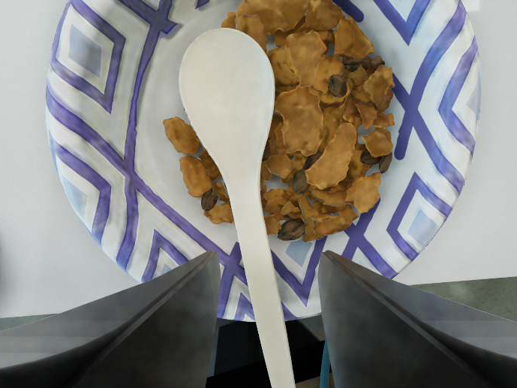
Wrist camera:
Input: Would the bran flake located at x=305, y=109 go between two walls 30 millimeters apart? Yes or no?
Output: yes
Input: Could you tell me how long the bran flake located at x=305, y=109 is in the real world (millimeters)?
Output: 27 millimeters
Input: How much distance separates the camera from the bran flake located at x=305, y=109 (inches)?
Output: 5.9 inches
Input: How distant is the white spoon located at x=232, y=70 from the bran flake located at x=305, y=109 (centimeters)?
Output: 3.1 centimeters
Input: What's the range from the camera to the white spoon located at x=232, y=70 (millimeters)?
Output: 146 millimeters
